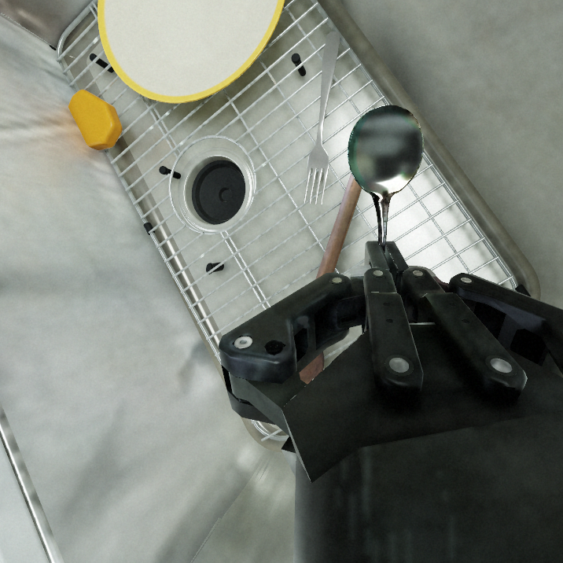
<question>Edge to edge, how wide is the orange block at pixel (93, 112), in inches? Number only.</question>
<answer>2.2</answer>
<question>Distance from camera: which is greater, the sink rack at pixel (148, 229) or the fork at pixel (321, 159)?</question>
<answer>sink rack</answer>
<question>Compute the real length of the orange block at pixel (93, 112). (in inches) Number only.</question>
<answer>3.4</answer>
<question>Could you estimate how far the shiny metal utensil at pixel (395, 133) is from the camera, in inches? Number only.</question>
<answer>6.0</answer>
